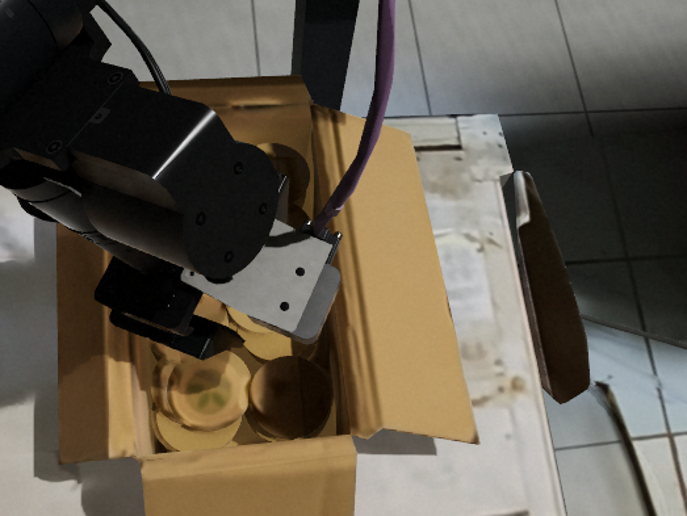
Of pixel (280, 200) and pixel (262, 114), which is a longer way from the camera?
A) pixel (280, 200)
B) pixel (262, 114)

B

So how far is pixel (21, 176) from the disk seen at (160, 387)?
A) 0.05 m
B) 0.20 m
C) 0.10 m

B

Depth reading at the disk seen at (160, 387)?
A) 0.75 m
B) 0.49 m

B

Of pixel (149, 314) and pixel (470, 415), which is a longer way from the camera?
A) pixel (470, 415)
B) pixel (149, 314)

A

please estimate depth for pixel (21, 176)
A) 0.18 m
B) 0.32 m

B

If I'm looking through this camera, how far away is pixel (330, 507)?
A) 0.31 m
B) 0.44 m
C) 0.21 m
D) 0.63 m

B

